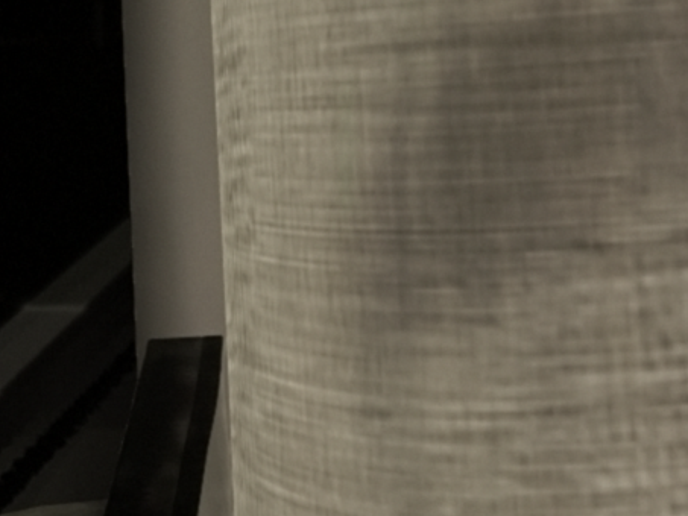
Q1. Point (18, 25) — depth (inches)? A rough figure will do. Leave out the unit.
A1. 50

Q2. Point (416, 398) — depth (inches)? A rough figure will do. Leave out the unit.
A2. 7

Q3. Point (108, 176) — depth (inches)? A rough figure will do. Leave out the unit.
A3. 51

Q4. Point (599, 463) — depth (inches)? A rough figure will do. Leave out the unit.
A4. 7

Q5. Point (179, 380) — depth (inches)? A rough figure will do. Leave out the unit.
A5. 6

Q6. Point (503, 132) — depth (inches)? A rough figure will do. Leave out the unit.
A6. 6

